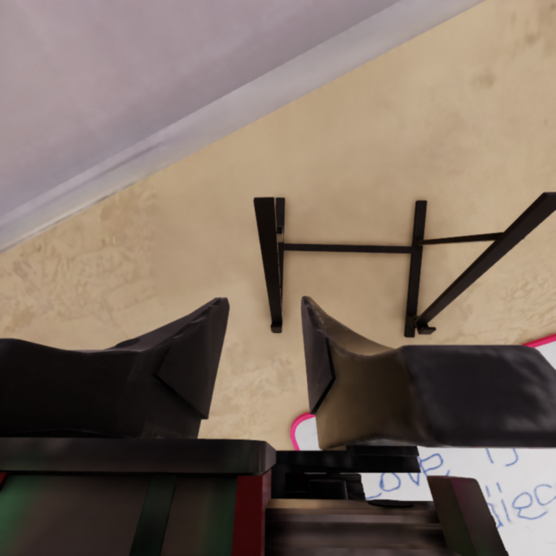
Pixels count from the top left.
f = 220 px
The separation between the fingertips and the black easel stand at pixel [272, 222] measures 4.4 cm.
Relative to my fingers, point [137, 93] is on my left.
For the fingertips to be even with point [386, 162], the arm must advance 16.7 cm.
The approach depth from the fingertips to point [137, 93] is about 17.7 cm.
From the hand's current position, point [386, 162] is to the right.
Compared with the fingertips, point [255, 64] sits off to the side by 1.6 cm left.
